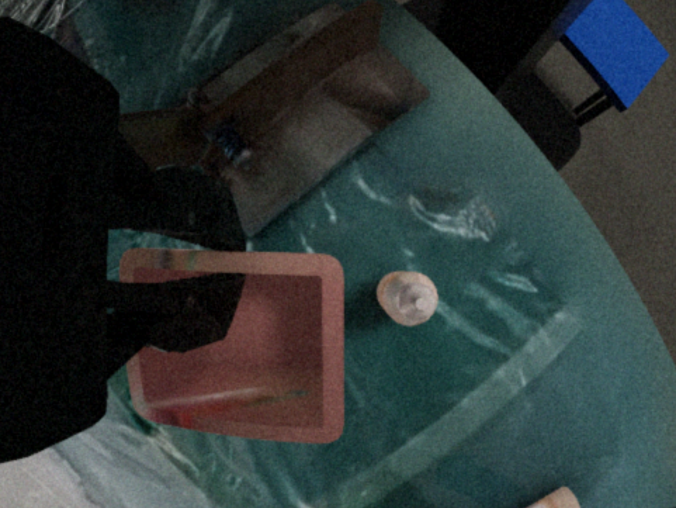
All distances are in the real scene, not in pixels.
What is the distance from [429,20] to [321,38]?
0.683 meters

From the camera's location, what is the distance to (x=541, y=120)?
0.711 meters

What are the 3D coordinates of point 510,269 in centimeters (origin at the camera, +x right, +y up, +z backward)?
(15.1, -1.6, -29.1)

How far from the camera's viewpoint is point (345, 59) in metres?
0.278

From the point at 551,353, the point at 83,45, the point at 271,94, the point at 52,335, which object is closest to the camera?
the point at 52,335

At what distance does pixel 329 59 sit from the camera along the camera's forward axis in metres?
0.262

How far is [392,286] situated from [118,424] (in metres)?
0.315

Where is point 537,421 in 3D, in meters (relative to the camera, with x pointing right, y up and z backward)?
(0.187, -0.166, -0.283)

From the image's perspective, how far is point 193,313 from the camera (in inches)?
5.26

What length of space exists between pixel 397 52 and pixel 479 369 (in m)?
0.303

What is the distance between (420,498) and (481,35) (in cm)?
57.3

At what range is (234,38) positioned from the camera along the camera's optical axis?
1.013ft

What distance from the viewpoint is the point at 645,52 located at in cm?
56.1

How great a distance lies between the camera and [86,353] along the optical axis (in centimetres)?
6.4

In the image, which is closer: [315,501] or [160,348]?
[160,348]

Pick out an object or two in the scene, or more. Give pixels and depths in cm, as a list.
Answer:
- brown angled metal bracket (274,94): 25.5 cm

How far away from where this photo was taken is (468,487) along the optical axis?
28.3 cm

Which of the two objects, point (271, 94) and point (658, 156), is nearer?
point (271, 94)
